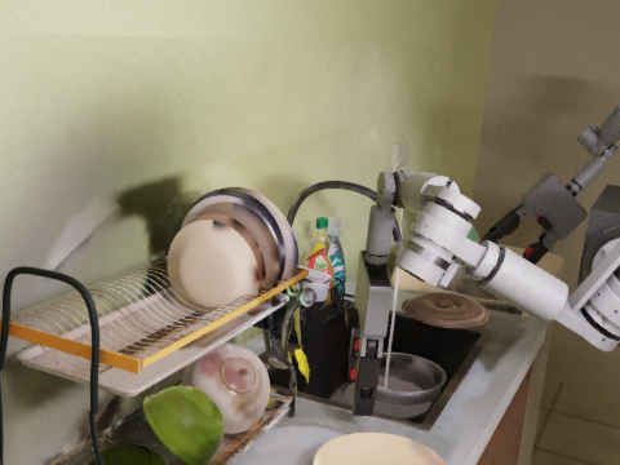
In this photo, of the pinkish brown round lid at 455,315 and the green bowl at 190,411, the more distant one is the pinkish brown round lid.
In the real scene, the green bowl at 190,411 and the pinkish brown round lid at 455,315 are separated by one hundred ten centimetres, point to point.
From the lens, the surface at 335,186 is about one hundred ninety-two centimetres away.
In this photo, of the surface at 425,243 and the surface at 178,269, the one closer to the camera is the surface at 425,243.
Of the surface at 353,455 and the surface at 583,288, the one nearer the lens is the surface at 583,288.
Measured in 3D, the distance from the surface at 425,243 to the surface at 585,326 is twenty-nine centimetres.
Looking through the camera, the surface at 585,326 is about one hundred twenty-one centimetres away.
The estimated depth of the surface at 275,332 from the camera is two hundred two centimetres.
